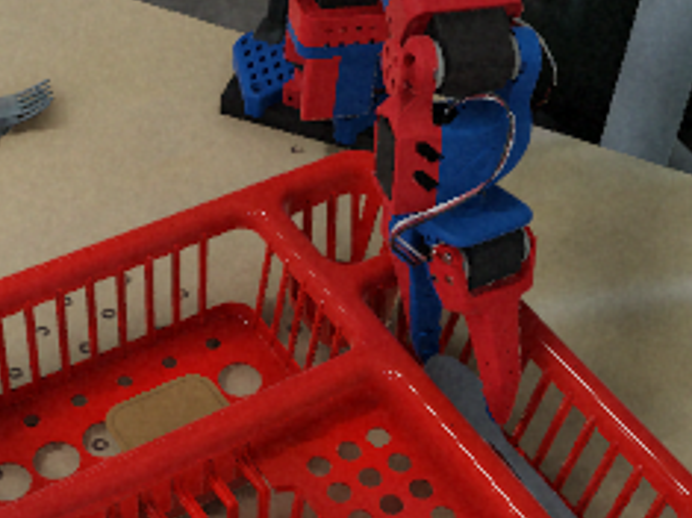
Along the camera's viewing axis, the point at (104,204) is 82.9 cm out.
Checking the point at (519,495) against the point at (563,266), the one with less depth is the point at (519,495).
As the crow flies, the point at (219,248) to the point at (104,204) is 7.0 cm.
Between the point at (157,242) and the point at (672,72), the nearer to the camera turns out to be the point at (157,242).
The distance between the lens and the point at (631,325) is 80.4 cm.
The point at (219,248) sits 81.4 cm from the camera.
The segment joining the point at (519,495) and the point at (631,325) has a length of 20.1 cm.
